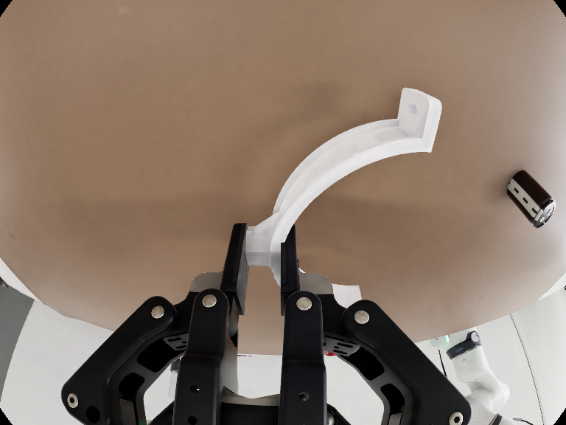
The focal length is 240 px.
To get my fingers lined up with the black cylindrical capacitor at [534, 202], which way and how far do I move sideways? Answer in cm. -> 20.6 cm to the right
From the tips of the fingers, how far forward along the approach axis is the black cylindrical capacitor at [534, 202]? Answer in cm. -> 0.9 cm
